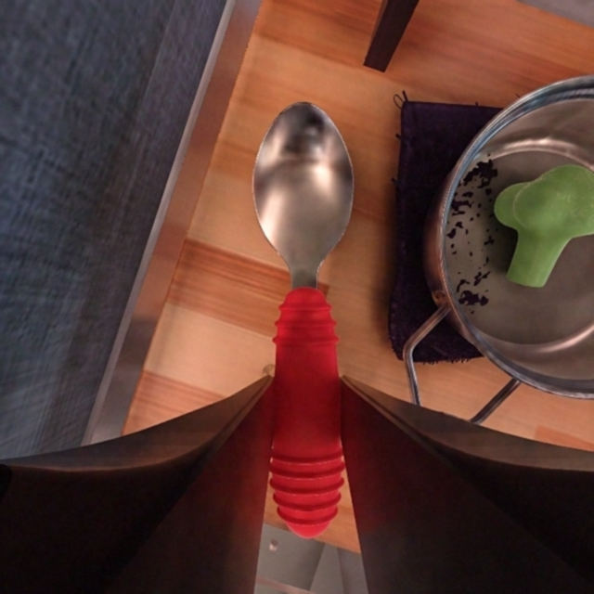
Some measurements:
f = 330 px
The along-axis distance from the fingertips to the green vegetable at (571,211) works out to 2.8 centimetres.
To bring the tool in line with the green vegetable at (571,211), nudge it right.
